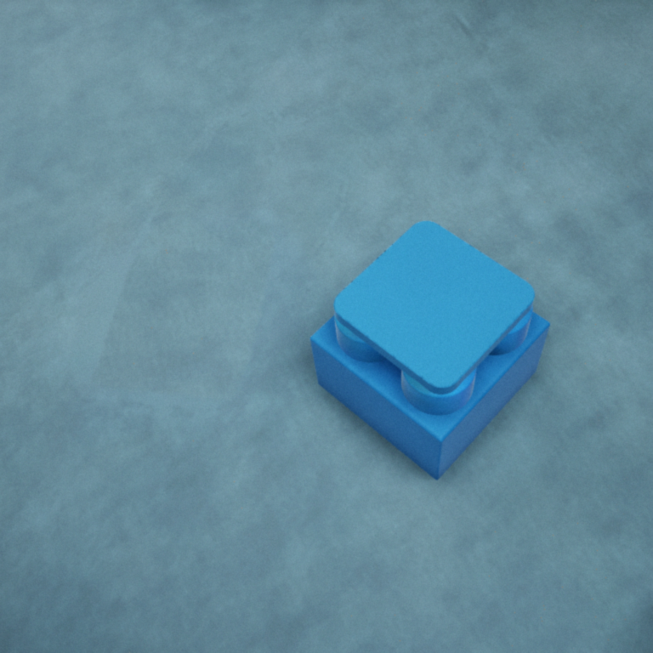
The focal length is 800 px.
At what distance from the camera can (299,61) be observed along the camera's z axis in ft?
1.426

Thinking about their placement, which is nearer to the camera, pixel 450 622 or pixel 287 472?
pixel 450 622

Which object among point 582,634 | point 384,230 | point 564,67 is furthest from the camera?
point 564,67

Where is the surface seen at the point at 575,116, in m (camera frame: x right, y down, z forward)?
(0.124, -0.104, 0.397)

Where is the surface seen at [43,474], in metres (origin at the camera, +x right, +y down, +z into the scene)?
(-0.113, 0.059, 0.318)

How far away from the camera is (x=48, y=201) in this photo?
15.54 inches

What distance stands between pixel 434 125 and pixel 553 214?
3.11 inches

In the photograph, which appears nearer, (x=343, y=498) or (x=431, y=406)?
(x=431, y=406)

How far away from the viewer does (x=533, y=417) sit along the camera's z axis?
12.38 inches

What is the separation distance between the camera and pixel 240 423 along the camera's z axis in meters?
0.323

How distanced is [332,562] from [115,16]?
0.345 m

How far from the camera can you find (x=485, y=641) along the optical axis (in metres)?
0.273

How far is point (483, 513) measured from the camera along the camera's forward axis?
0.971 ft

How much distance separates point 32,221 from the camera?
1.275 ft

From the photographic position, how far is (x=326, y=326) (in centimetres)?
29.9

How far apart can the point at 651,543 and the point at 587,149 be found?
0.192 m

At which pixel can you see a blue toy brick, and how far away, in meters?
(440, 326), 0.272 meters

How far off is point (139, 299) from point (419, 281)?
0.461 ft
